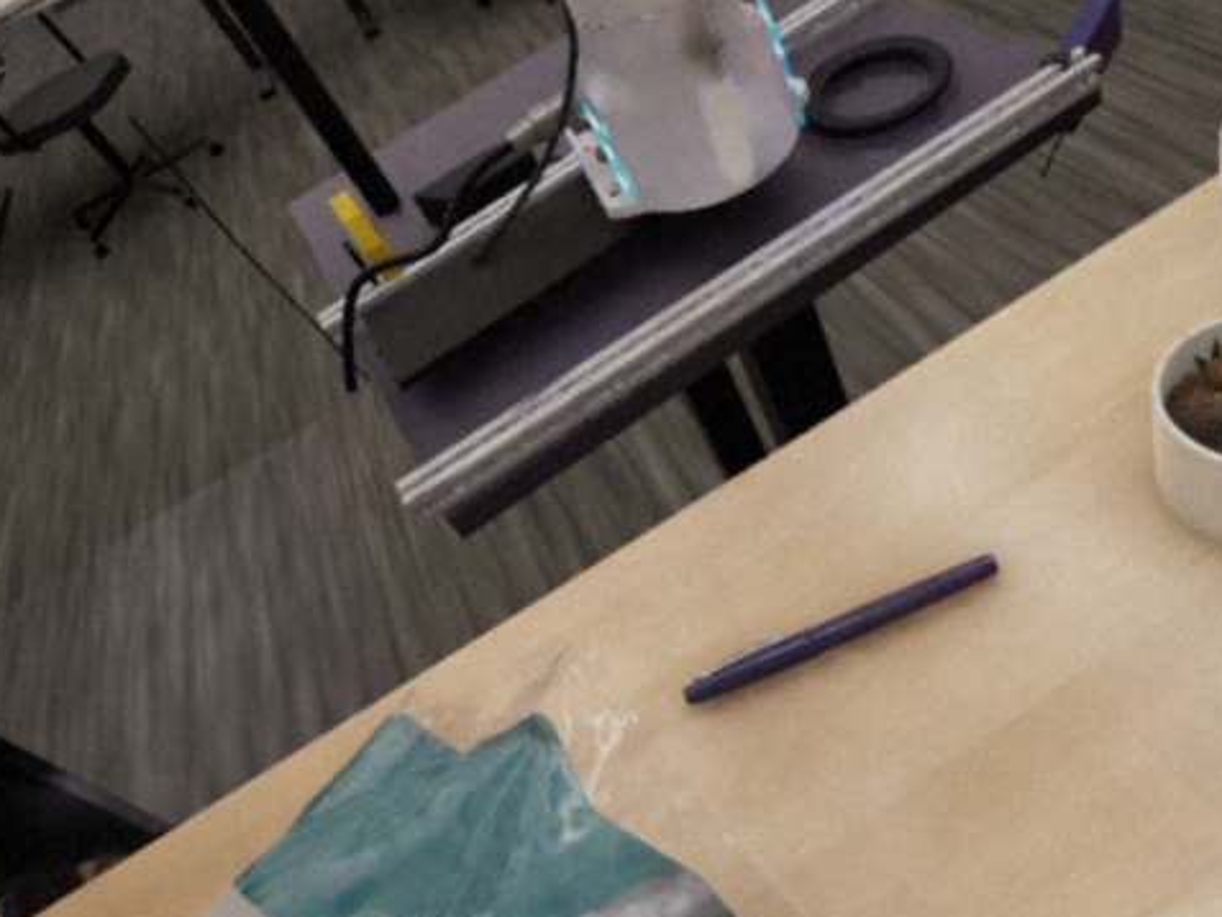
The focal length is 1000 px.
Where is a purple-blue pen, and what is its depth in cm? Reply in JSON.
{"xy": [731, 680], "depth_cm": 42.2}
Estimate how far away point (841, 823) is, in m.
0.38
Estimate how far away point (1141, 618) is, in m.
0.39
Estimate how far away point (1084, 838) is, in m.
0.35
